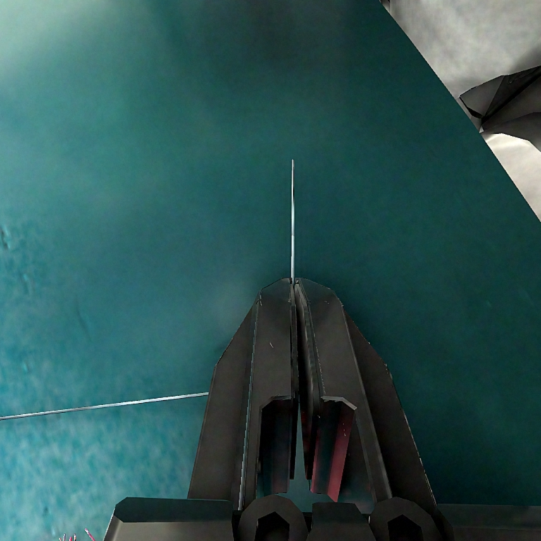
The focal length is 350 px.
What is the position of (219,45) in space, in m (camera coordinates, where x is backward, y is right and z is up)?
(-0.134, -0.020, 0.086)

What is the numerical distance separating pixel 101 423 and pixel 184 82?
12.1 cm

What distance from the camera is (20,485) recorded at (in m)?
0.103

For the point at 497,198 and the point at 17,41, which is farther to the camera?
the point at 17,41

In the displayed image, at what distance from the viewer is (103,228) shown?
4.71 inches

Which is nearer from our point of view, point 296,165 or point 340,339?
point 340,339

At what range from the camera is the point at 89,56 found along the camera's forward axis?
0.443 feet

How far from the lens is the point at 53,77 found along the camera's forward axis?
5.26 inches

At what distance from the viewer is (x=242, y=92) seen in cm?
12.9

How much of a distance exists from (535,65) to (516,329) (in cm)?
16.3

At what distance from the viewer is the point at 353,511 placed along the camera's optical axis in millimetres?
27

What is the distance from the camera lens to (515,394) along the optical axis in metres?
0.104

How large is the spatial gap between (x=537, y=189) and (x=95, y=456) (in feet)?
0.779

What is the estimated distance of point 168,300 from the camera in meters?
0.114

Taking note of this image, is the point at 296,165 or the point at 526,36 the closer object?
the point at 296,165

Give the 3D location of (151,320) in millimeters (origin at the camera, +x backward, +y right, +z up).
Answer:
(-112, -38, -16)

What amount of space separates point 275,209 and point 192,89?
57mm
